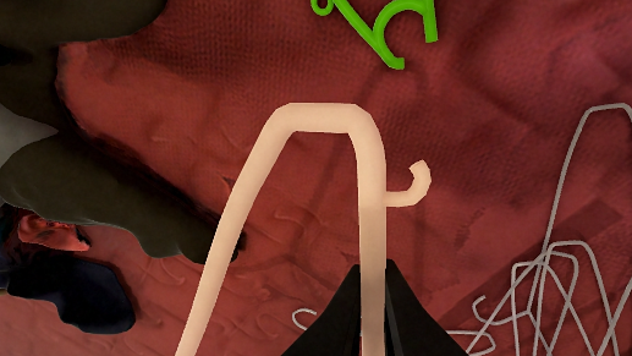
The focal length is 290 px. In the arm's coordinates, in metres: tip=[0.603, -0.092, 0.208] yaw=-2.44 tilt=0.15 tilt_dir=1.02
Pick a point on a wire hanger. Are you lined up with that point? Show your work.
Wire hanger: pixel (624, 296)
Where the gripper would land: (398, 140)
Gap right in the image ≈ 0.185 m
Gap up in the image ≈ -0.116 m
Image right, in the arm's axes = (cos(yaw), sin(yaw)) = (cos(-2.44), sin(-2.44)) = (-0.764, -0.645)
Image up, in the arm's axes = (-sin(yaw), cos(yaw)) = (0.645, -0.764)
Move = gap right × image right + gap up × image up = 0.185 × (-0.764, -0.645) + (-0.116) × (0.645, -0.764) = (-0.216, -0.031) m
Goal = tip + move = (0.603, -0.092) + (-0.216, -0.031) = (0.387, -0.123) m
Distance to move = √((-0.216)² + (-0.031)²) = 0.218 m
Lined up (within 0.02 m)? 0.218 ≥ 0.02, so no
